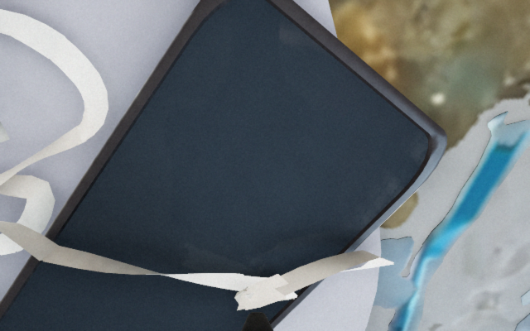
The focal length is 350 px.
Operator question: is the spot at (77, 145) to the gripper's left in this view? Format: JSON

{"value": true}

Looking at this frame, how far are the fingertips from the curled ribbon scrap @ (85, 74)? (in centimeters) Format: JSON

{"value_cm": 8.7}

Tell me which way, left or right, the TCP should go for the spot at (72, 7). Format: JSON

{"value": "left"}

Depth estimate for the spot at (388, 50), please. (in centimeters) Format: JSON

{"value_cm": 10.3}

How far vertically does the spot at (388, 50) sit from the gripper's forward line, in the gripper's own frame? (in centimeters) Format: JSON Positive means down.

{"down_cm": -7.8}

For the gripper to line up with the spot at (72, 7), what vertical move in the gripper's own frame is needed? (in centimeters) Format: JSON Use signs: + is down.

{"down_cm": -8.9}

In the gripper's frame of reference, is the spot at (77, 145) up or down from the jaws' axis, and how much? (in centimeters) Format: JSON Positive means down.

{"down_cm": -5.3}

